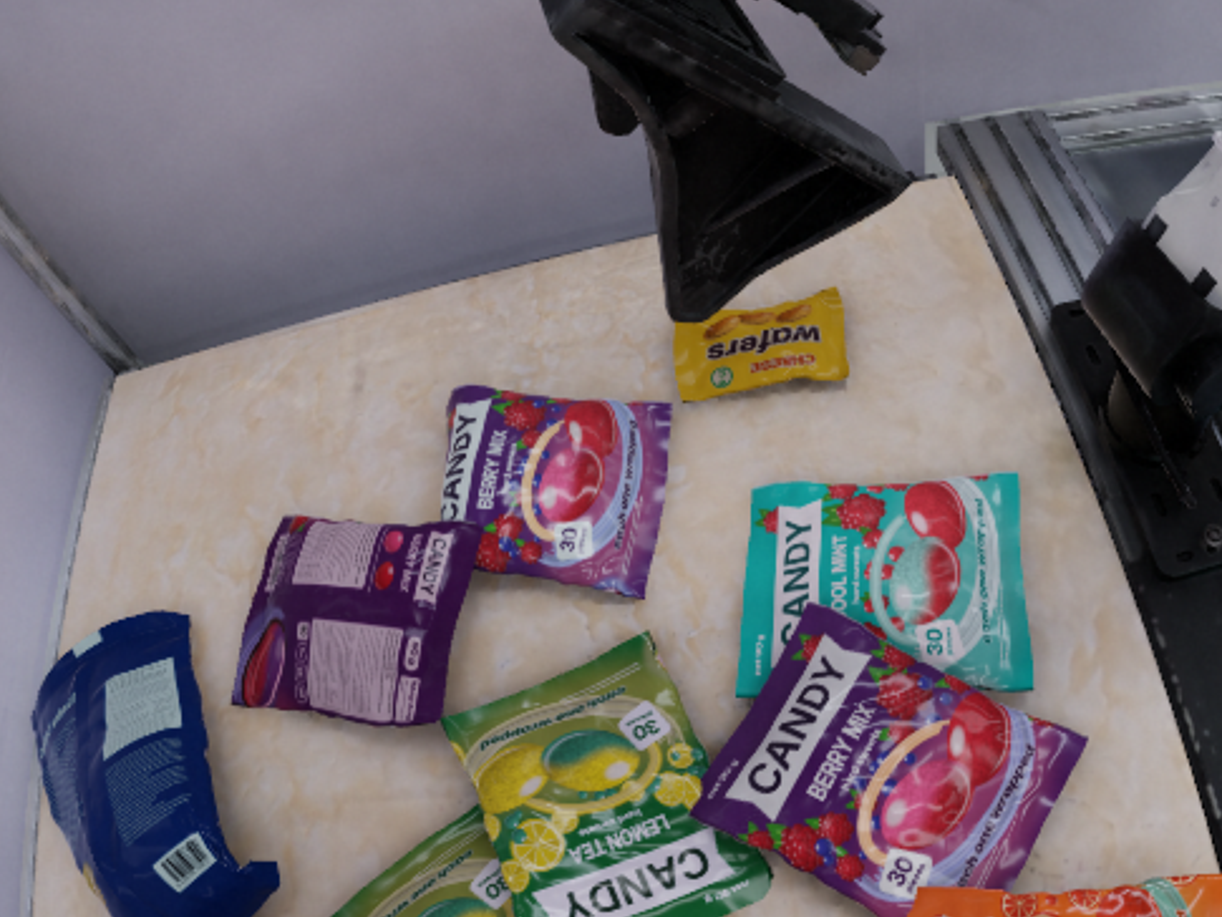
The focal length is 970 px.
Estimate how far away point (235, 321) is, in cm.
80.4
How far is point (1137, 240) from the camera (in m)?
0.429
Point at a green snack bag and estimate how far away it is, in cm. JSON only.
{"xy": [585, 860], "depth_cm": 45.2}
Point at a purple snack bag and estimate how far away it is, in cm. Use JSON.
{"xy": [905, 736], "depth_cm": 44.9}
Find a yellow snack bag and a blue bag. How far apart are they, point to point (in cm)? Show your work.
Yellow snack bag: pixel (734, 356), depth ≈ 62.1 cm
Blue bag: pixel (127, 719), depth ≈ 50.3 cm
Gap in the image plane ≈ 42.7 cm
Depth gap = 62.1 - 50.3 = 11.8 cm
Distance = √(gap in the image plane² + depth gap²) = √(42.7² + 11.8²) = 44.3 cm
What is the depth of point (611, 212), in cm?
77.2
